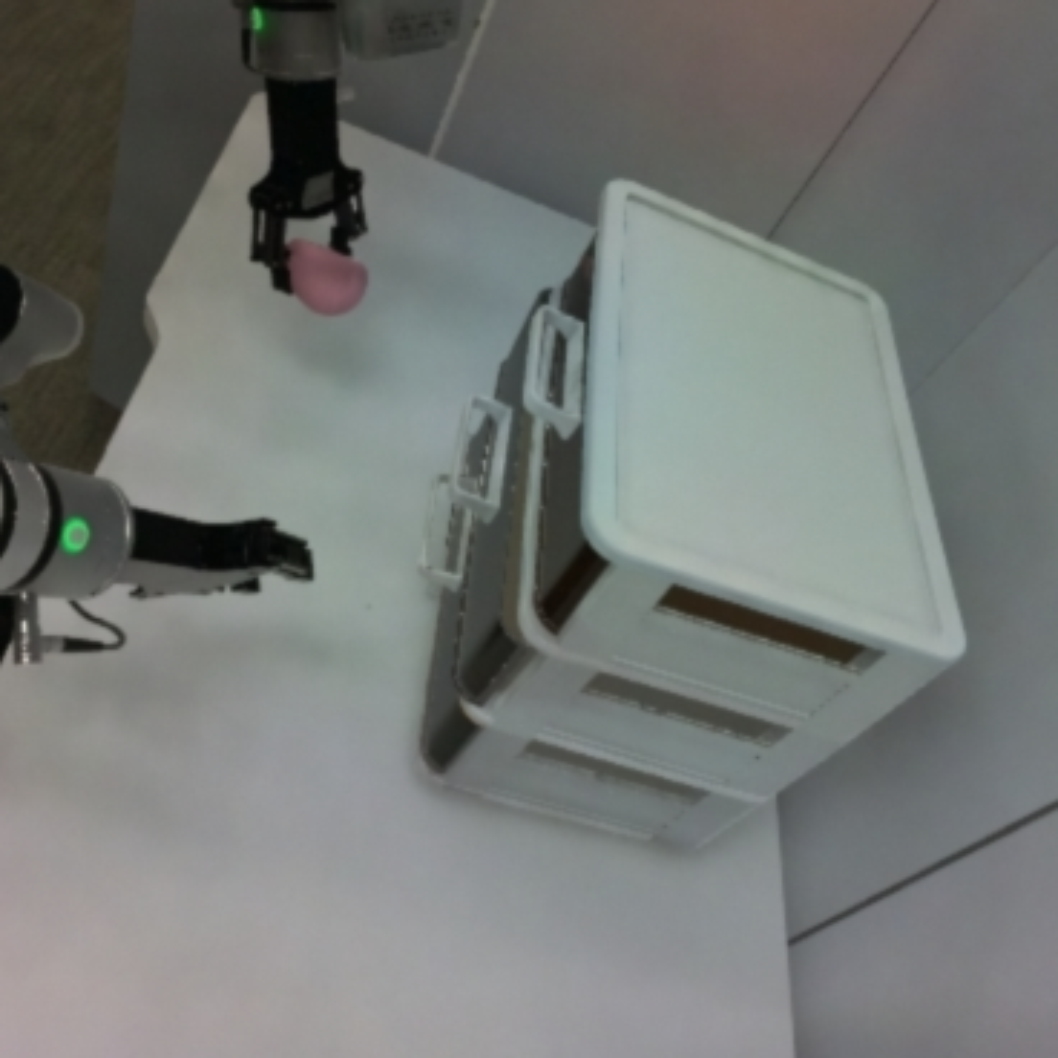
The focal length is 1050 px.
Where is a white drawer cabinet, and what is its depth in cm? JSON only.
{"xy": [763, 585], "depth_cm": 55.4}
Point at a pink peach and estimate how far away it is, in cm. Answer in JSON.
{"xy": [311, 274], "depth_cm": 76.2}
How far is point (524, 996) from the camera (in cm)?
67.7
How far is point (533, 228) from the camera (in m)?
1.192
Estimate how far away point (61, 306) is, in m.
0.441
